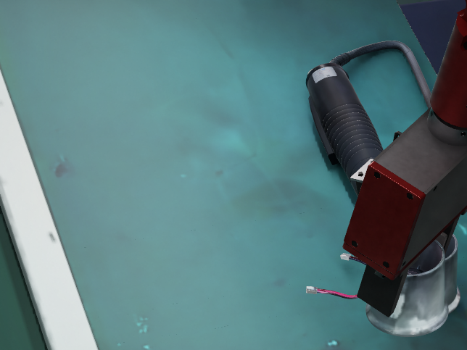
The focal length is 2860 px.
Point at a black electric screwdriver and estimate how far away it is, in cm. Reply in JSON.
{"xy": [343, 142], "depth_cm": 234.1}
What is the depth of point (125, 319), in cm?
220.5
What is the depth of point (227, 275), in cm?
225.1
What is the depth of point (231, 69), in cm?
247.4
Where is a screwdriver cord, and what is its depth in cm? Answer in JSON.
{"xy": [355, 52], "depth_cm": 247.6}
